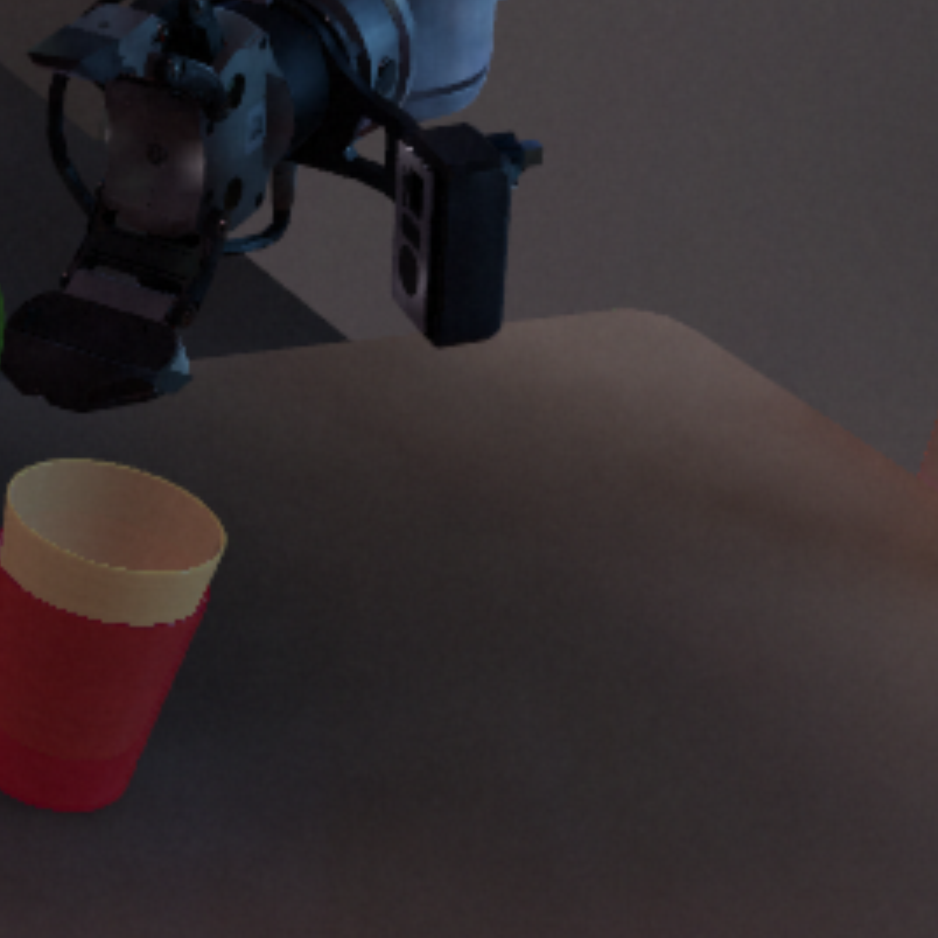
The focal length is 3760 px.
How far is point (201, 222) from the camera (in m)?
1.265
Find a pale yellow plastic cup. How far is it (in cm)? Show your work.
Position in the image: (78, 565)
Opposite edges: (3, 507), (213, 577)
Size in pixels = √((213 - 3)² + (577 - 507)²) = 221 px
Physical size ≈ 7.5 cm
Distance = focal length · physical size / size in pixels = 3760 · 7.5 / 221 = 127.6 cm
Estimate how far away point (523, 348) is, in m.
1.781
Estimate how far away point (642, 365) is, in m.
1.796
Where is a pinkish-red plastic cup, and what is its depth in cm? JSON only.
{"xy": [40, 659], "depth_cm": 127.3}
